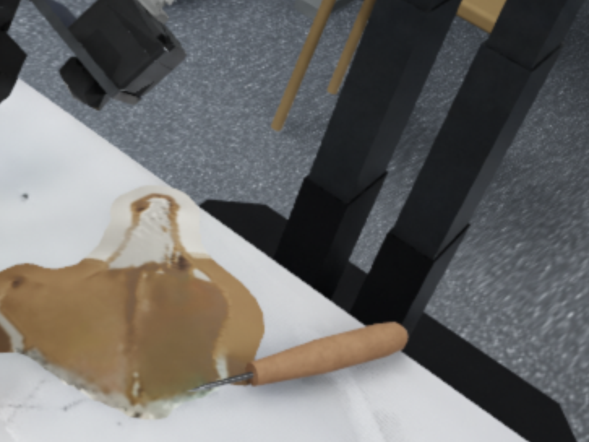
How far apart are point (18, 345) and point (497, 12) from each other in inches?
57.14

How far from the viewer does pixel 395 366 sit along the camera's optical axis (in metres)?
0.408

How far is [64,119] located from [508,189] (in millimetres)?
1736

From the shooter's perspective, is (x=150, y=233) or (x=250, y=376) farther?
(x=150, y=233)

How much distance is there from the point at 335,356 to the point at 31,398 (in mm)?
115

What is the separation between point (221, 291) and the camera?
403 millimetres

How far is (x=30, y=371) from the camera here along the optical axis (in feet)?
1.160

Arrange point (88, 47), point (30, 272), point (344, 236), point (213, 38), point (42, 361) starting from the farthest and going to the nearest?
point (213, 38) → point (344, 236) → point (30, 272) → point (42, 361) → point (88, 47)

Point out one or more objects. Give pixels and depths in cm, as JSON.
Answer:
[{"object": "brown scrap", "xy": [57, 324], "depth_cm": 36.5}]

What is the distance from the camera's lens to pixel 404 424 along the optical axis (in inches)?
15.23

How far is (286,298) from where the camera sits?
41.9 cm

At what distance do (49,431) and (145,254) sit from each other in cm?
9.1

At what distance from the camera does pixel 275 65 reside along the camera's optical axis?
2.212 meters

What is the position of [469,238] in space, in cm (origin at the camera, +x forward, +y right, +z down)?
(195.0, 33.4, 3.2)

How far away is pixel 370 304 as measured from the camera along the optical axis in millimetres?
970

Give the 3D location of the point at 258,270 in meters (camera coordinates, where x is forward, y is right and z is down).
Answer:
(0.426, -0.015, 0.021)

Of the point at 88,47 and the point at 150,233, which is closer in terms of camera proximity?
the point at 88,47

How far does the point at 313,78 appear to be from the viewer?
221.7 centimetres
